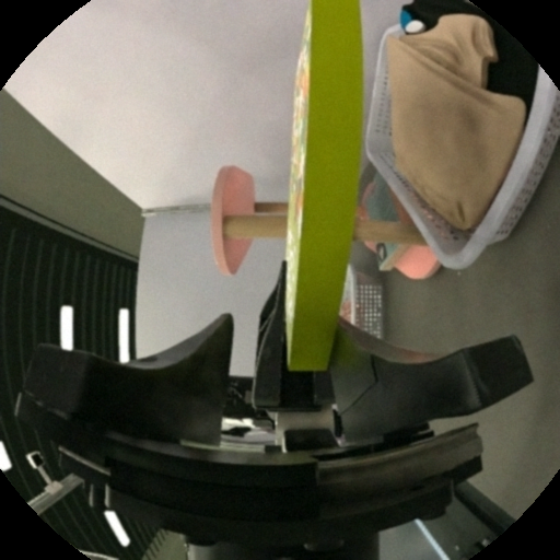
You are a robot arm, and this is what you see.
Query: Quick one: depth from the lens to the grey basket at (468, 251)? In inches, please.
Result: 6.2 in
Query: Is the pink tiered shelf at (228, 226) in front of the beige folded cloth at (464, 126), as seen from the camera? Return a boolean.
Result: false
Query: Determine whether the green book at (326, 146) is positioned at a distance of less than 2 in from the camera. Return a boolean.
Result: false
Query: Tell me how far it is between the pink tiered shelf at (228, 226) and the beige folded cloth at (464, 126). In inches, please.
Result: 11.5 in
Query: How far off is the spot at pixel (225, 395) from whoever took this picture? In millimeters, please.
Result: 116 mm
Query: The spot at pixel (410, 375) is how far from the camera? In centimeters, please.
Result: 4.9 cm
